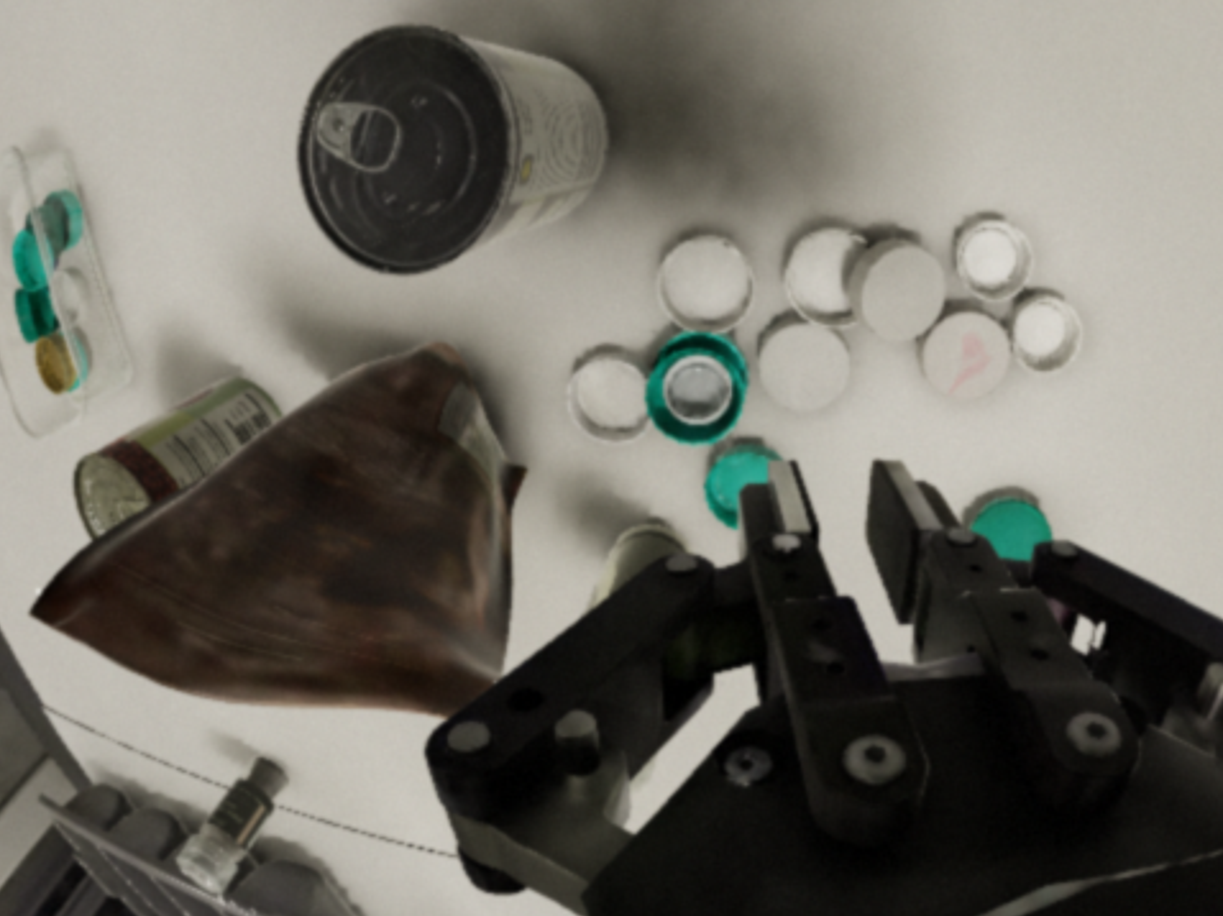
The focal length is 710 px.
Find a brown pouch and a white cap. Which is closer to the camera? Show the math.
Brown pouch: at (351, 489), depth ~ 24.7 cm
White cap: at (715, 282), depth ~ 29.1 cm
Depths: 24.7 < 29.1
Closer: brown pouch
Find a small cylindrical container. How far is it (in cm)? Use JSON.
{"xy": [262, 791], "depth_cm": 47.8}
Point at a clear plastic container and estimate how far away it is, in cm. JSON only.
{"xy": [1, 200], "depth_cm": 31.3}
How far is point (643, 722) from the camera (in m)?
0.103
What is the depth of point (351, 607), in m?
0.196
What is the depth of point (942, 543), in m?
0.120
